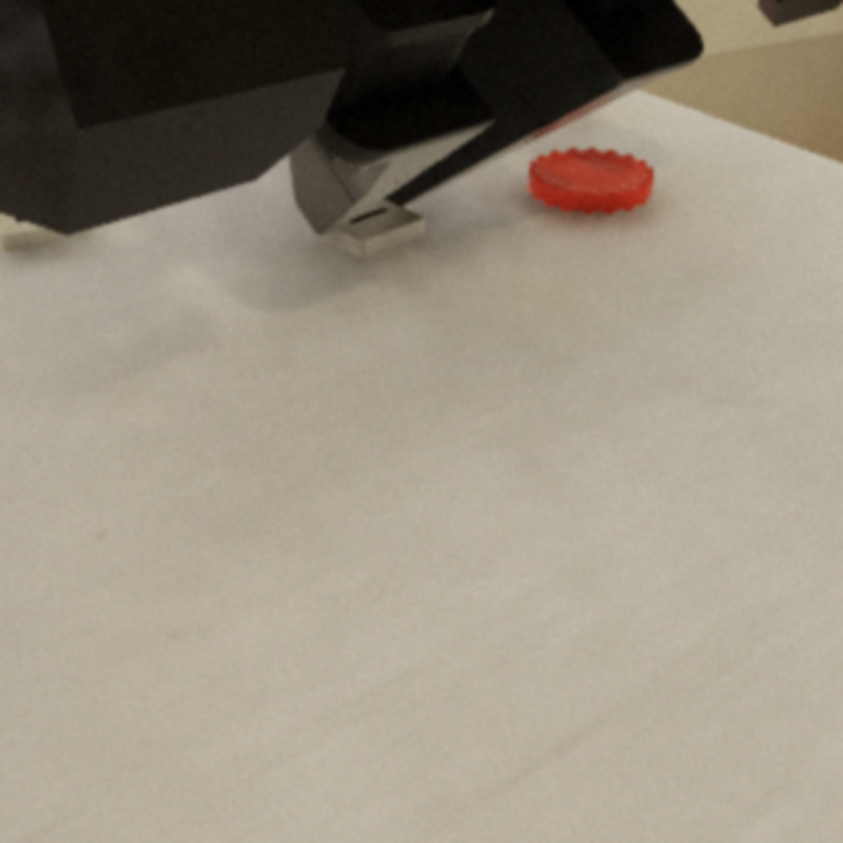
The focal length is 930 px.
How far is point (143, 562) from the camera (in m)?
0.132
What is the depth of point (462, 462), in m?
0.151
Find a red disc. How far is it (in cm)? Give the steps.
Pixel: (567, 172)
Edge pixels: (530, 181), (652, 181)
Span in pixels = 652 − 530 = 122 px
Real span ≈ 3.0 cm
Depth = focal length × real span / span in pixels = 930 × 3.0 / 122 = 22.9 cm
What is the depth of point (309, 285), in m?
0.200
